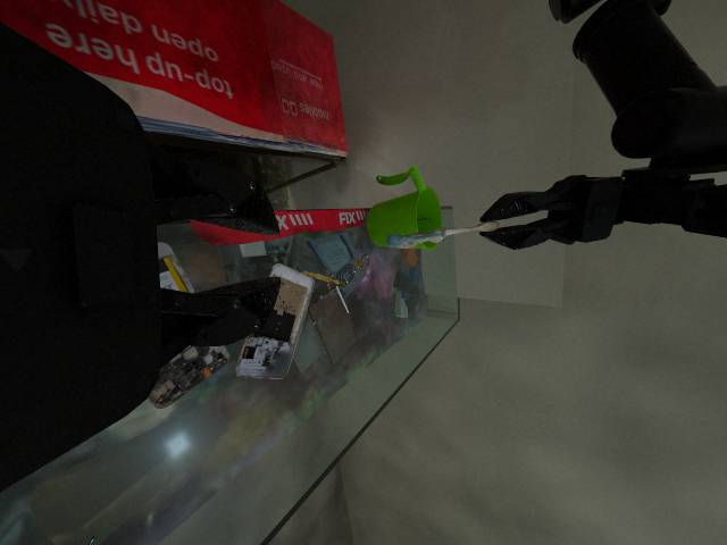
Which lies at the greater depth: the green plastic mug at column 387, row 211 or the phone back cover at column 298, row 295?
The green plastic mug.
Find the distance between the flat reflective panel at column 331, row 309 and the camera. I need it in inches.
17.0 in.
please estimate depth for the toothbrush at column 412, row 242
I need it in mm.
310 mm.
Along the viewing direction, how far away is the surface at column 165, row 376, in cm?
24.4 cm.
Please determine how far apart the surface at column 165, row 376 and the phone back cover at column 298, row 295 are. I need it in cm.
17.7 cm.
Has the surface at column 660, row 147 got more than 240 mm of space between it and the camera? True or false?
True.
